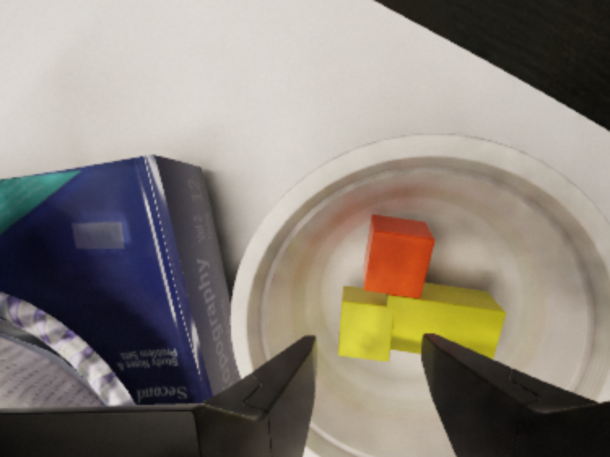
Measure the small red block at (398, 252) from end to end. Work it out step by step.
Physical size ≈ 3.7 cm
Edges: (392, 294), (403, 219)
Size in the image = √((403 − 392)² + (294 − 219)²) = 76 px
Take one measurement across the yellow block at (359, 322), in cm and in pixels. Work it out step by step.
Physical size ≈ 2.6 cm
Edges: (340, 321), (393, 325)
Size in the image = √((393 − 340)² + (325 − 321)²) = 53 px
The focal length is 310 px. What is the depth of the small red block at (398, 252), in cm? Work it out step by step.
Depth = focal length × physical size / size in the image = 310 × 3.7 / 76 = 15.1 cm
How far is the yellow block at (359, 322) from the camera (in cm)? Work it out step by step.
Depth = focal length × physical size / size in the image = 310 × 2.6 / 53 = 15.2 cm
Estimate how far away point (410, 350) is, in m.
0.155
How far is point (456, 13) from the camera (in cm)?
79.0
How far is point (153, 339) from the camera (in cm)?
15.2
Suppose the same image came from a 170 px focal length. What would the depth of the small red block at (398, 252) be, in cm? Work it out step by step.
Depth = focal length × physical size / size in the image = 170 × 3.7 / 76 = 8.3 cm
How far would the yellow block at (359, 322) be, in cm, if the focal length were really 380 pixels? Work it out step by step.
Depth = focal length × physical size / size in the image = 380 × 2.6 / 53 = 18.6 cm
